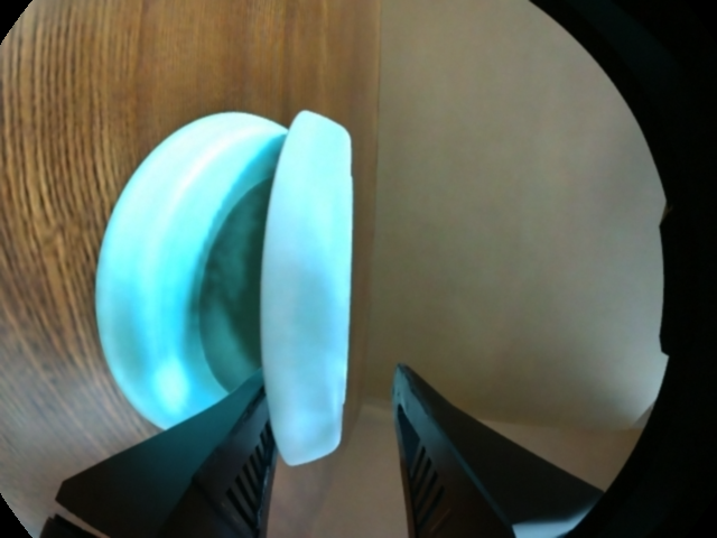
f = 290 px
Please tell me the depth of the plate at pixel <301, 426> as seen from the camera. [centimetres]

7.8 centimeters.

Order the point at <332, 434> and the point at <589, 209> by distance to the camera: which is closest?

The point at <332, 434>.

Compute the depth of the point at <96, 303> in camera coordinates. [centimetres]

6.8 centimeters.

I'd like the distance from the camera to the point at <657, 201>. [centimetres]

26.5 centimeters.

